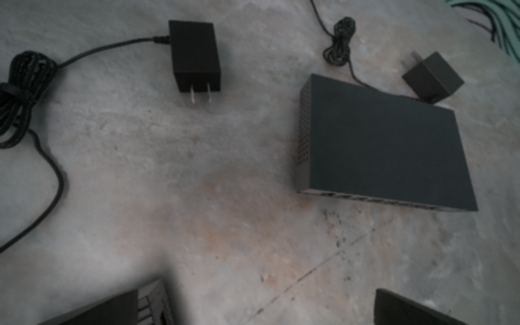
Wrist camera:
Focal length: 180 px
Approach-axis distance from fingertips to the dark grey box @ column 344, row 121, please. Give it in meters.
Around 0.078 m.
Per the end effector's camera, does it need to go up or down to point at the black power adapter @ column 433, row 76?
Up.
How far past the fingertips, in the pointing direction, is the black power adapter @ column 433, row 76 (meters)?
Around 0.127 m.
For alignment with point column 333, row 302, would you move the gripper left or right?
Right.
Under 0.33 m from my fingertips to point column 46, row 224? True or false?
True.
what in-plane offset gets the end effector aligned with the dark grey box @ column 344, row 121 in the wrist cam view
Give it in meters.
0.071 m to the right / 0.091 m up.
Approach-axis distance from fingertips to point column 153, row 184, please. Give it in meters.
Around 0.059 m.
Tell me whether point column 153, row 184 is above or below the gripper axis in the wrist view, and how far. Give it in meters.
0.041 m up.
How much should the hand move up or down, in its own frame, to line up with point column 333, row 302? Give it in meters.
0.048 m down.
